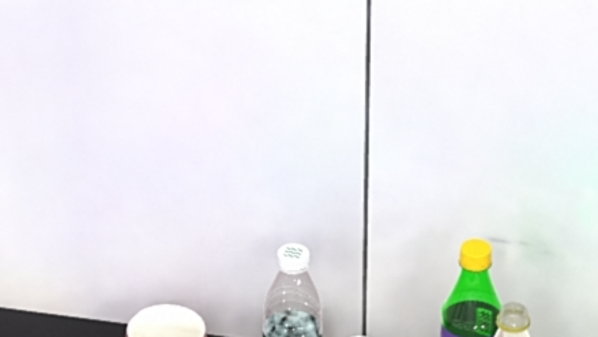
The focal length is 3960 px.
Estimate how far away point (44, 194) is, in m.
4.05
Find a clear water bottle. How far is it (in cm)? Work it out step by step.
Location: (288, 304)
Opposite edges: (263, 325), (321, 325)
Apparent size = 321 - 263 = 58 px
Real size ~ 5.8 cm
Depth = focal length * real size / apparent size = 3960 * 5.8 / 58 = 396.0 cm
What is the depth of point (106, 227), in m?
4.06
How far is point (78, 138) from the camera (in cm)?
399.8
